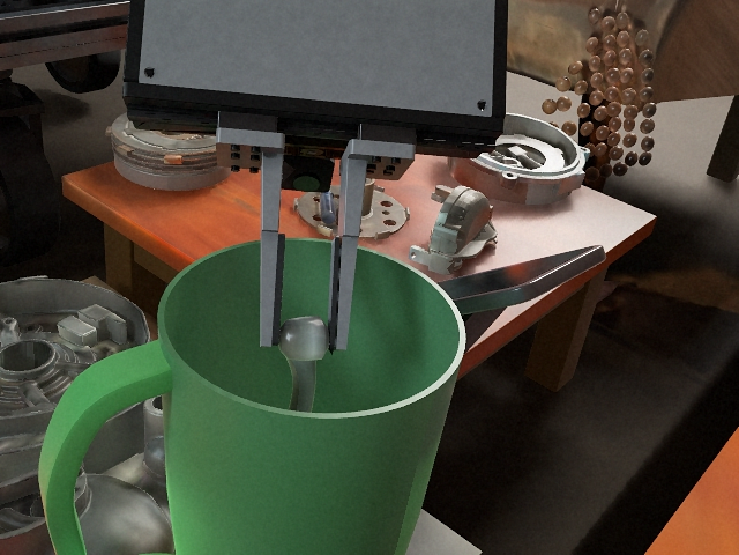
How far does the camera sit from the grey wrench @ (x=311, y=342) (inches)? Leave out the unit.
13.1
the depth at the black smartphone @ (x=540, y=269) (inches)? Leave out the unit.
16.8
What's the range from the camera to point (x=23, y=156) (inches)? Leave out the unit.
29.5
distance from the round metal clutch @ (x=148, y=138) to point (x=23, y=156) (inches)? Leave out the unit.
6.5
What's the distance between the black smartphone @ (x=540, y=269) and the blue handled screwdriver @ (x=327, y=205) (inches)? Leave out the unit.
9.9
